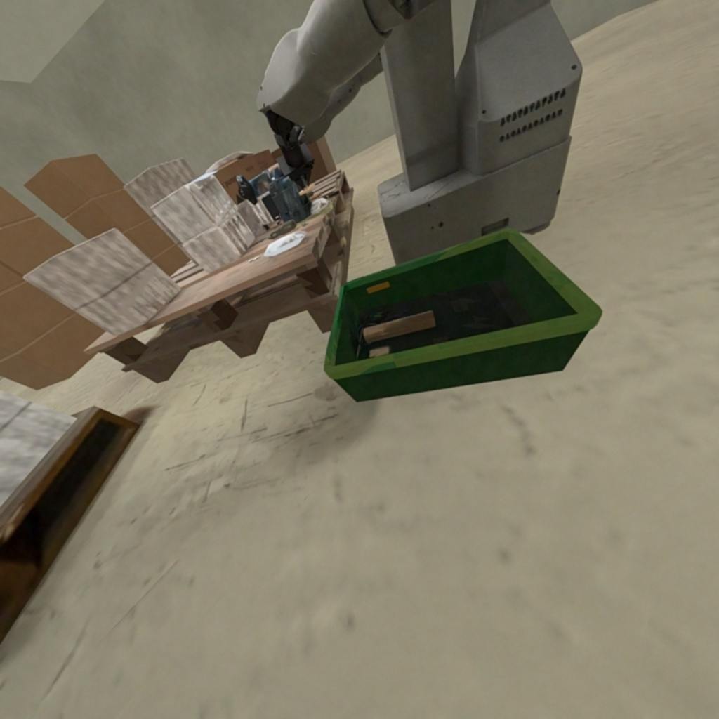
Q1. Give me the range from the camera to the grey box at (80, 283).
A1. Approx. 26.4 inches

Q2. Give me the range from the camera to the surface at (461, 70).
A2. Approx. 25.4 inches

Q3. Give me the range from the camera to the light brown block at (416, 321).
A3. Approx. 21.8 inches

